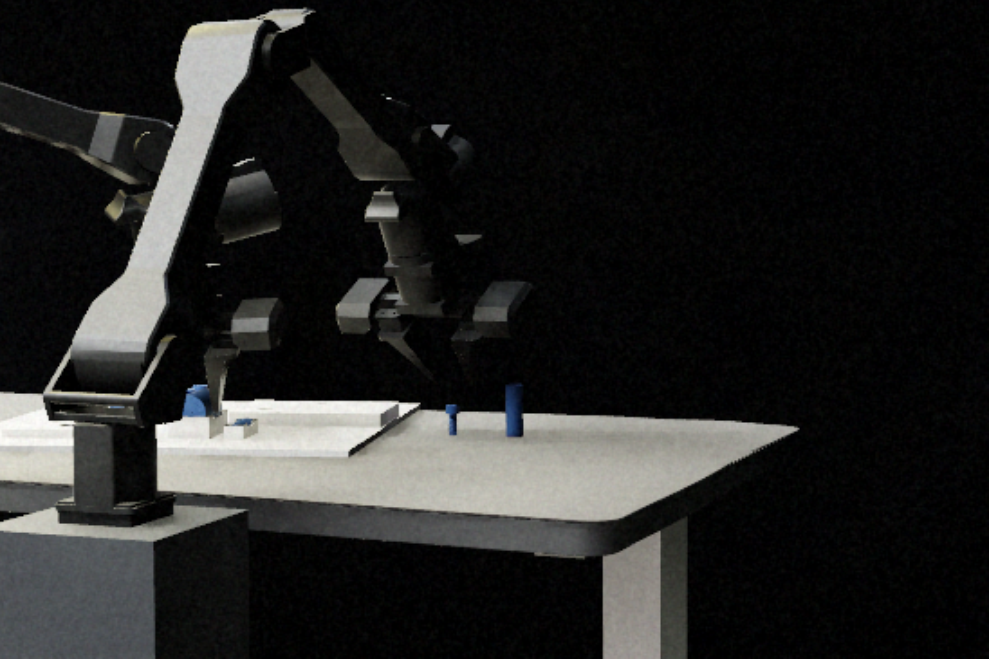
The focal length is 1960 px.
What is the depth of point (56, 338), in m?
2.688
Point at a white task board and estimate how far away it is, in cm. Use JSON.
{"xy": [323, 439], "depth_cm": 177.6}
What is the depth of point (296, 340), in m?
2.537
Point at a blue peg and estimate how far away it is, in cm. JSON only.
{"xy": [515, 408], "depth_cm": 183.1}
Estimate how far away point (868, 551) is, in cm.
224.8
